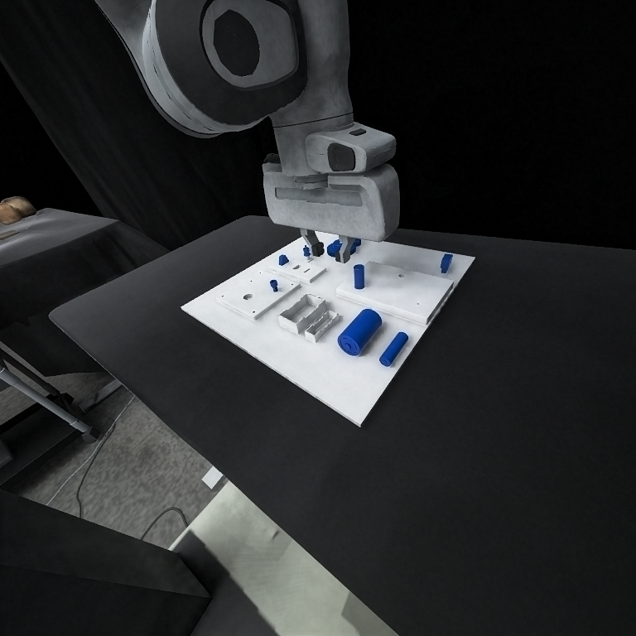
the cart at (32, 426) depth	119.3 cm
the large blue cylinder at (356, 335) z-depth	30.1 cm
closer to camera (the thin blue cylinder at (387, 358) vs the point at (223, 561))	The thin blue cylinder at (387, 358)
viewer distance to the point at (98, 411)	132.2 cm
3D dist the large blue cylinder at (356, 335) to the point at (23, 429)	174.8 cm
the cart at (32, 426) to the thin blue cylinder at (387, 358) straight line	174.6 cm
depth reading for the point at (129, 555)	42.3 cm
